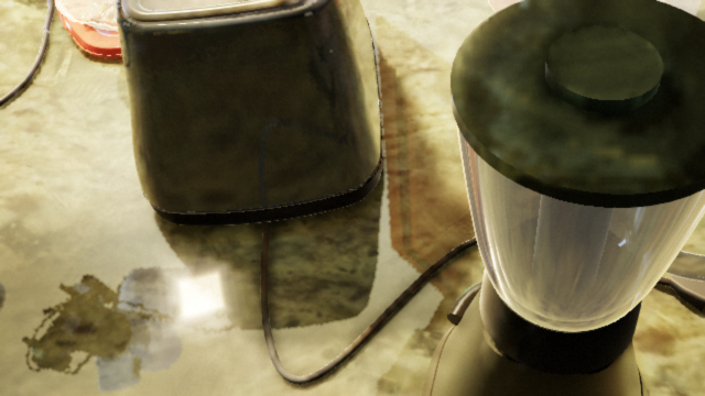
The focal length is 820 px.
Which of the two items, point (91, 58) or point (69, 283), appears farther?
point (91, 58)

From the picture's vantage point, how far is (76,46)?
78.9 centimetres

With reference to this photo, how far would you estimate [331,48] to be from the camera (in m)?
0.527

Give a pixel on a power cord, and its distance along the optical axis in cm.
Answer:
(46,26), 80.2 cm

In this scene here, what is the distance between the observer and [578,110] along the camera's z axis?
28.1 cm

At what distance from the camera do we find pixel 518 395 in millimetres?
410

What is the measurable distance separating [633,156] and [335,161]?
34.3 cm

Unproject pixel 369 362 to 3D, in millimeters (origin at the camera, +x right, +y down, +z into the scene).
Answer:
(11, 110, 547)

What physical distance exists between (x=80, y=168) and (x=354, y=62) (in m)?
0.271

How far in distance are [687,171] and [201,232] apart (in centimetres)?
43.3

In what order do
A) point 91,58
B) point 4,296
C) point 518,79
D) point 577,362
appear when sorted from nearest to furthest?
point 518,79 < point 577,362 < point 4,296 < point 91,58

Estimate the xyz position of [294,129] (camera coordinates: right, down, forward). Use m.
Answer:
(-0.040, -0.048, 0.564)

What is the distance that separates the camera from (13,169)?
689mm

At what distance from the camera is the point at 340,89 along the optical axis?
55.2 centimetres

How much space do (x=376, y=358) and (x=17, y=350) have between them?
9.97 inches

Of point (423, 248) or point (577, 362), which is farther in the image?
point (423, 248)

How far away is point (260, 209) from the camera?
0.614 m

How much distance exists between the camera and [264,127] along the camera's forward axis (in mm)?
559
